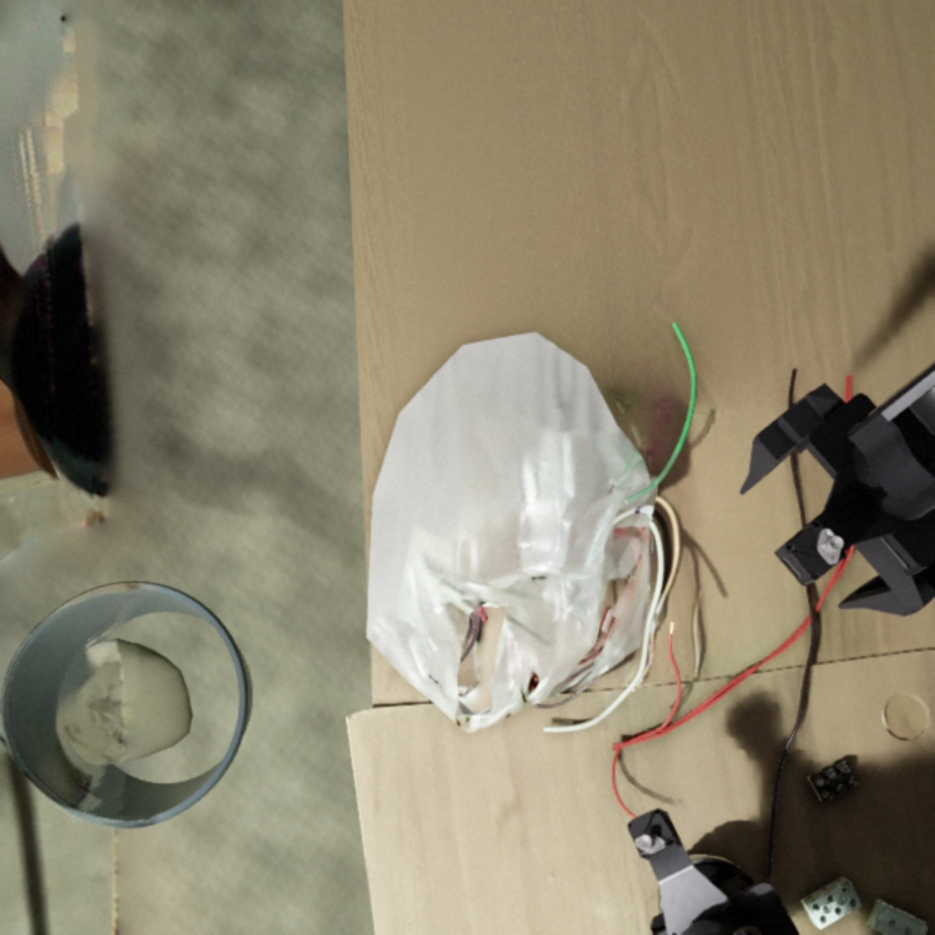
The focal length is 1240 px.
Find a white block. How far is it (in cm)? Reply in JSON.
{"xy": [846, 902], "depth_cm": 92.9}
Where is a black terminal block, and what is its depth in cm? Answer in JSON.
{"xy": [833, 776], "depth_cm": 94.8}
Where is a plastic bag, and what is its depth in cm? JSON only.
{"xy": [500, 439], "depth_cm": 95.7}
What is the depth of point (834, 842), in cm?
95.4
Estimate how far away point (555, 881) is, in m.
0.951
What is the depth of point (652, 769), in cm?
96.4
